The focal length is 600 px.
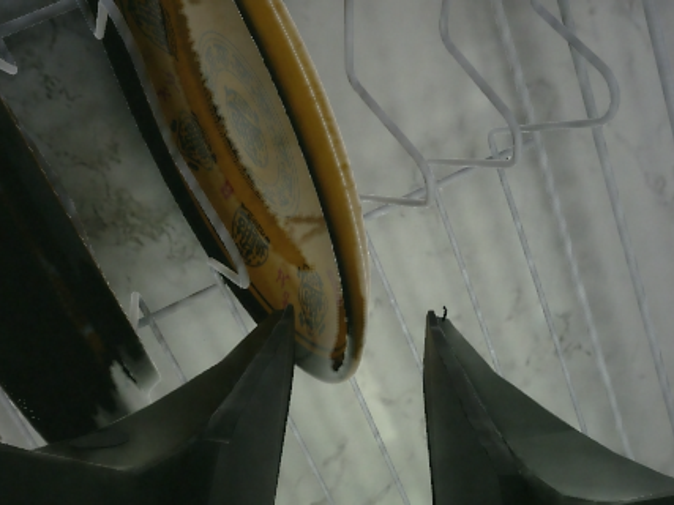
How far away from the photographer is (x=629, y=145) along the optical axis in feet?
0.913

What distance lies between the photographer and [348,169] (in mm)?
111

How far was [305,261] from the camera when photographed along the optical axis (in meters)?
0.183

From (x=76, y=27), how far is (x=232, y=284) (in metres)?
0.111

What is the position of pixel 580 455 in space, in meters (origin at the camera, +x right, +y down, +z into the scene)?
(0.029, 0.024, 0.072)

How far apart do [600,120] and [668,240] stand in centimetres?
14.5

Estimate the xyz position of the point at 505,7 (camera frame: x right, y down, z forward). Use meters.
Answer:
(0.070, -0.102, 0.252)

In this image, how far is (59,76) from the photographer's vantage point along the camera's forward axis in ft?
0.739

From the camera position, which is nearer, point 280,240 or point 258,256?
point 280,240

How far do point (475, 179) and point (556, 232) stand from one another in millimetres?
49

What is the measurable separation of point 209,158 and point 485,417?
0.161 m

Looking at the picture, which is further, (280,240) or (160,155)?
(160,155)

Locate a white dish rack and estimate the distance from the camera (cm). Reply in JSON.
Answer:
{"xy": [580, 63], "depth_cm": 20.6}

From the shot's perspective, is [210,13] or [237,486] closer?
[237,486]

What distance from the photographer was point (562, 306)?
0.292 metres

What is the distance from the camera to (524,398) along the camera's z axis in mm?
93

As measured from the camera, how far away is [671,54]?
272 mm

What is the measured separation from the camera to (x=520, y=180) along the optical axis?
27.2 cm
